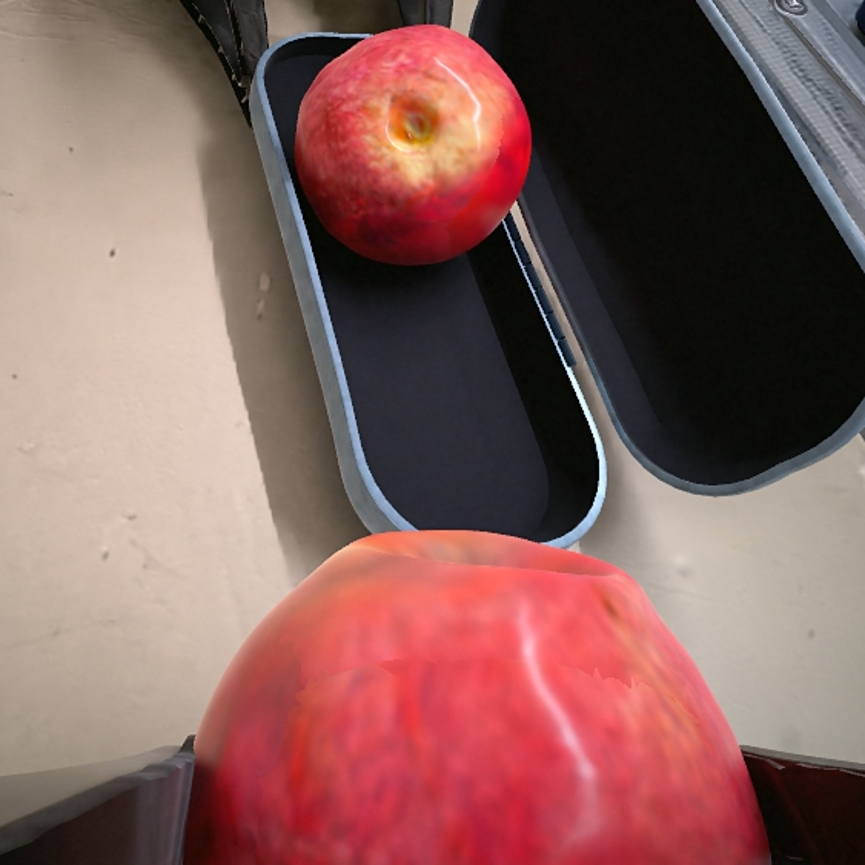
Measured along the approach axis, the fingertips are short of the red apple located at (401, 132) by 11.8 cm.
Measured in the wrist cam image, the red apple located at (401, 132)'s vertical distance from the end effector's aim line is 9.5 cm up.
